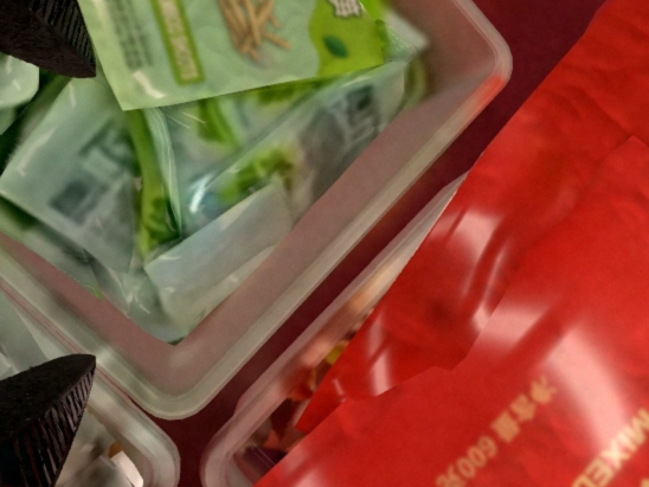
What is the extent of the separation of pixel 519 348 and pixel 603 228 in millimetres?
74

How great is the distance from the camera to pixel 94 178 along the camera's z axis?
27.5 centimetres

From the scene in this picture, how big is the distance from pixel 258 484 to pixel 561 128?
0.750 ft

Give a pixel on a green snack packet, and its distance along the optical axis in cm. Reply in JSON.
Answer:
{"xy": [296, 136], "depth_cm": 33.0}

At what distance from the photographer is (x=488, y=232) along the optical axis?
255 mm

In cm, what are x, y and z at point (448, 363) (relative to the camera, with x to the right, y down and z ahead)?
(5.7, 5.5, 24.3)

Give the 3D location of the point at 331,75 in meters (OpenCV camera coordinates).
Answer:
(0.004, -0.108, 0.334)

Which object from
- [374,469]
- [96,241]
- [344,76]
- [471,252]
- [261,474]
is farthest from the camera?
[344,76]

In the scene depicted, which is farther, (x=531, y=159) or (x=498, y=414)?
(x=531, y=159)

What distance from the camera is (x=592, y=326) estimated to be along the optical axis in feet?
0.81

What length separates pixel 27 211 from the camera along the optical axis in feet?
0.83

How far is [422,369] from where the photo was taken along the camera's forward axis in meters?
0.24

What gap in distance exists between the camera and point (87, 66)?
6.26 inches

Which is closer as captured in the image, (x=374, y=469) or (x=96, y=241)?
(x=374, y=469)

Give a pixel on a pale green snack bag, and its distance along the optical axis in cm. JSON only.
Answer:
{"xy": [167, 8], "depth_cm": 26.8}

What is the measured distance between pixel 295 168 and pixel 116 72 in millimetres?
122

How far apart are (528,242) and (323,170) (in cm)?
14.5

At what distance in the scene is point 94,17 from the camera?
9.90 inches

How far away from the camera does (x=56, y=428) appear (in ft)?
0.47
